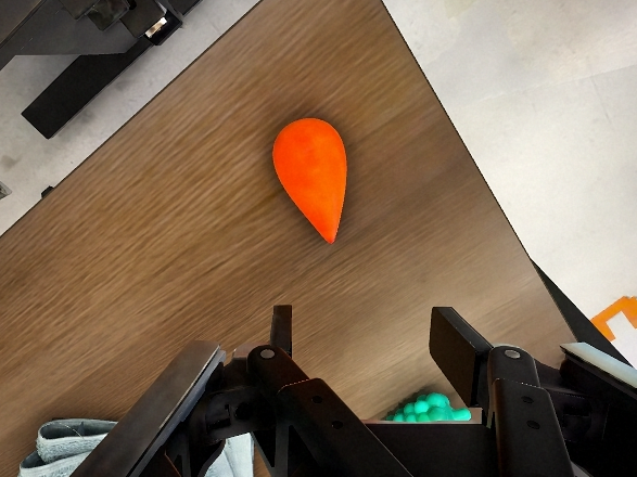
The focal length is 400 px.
- EE vertical move in image to aim at the orange carrot shaped toy at pixel (323, 171): up
- claw alignment to the point at (330, 113) (cm; count right and up as positive): [-0.6, 9.0]
- the point at (298, 16) vertical alignment error from the gripper's centerline, hand camera (cm; positive means up): 13.7
